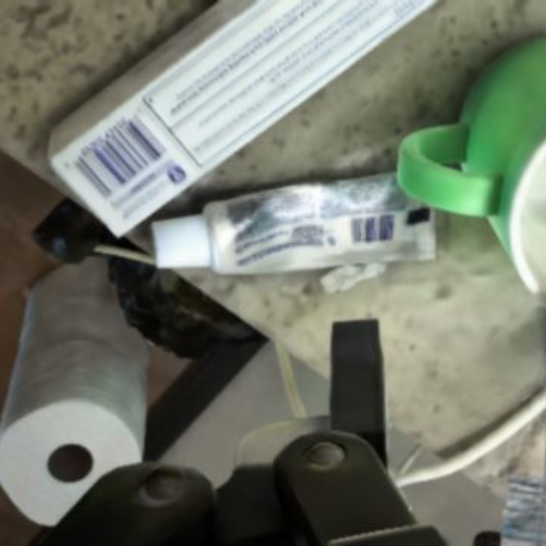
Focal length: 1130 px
For the jaws to point directly at the white cable, the camera frame direction is down.
The forward distance from the fingertips along the gripper's pointing direction to the white toothpaste box at [184, 125] is 192 millimetres.
The toothbrush at [540, 511] lies to the gripper's right.
Seen from the hand camera, aiming at the toothbrush at [540, 511] calls for a shift down.
Measured against the claw, the small white tube at [369, 210] lies left.
The approach-axis offset between the TCP and the white cable is 244 millimetres.
The left-right offset of the white toothpaste box at [184, 125] with respect to the end effector is 79 millimetres to the left.
Looking down the gripper's axis, the fingertips are behind the toothbrush at [540, 511] by 84 millimetres.
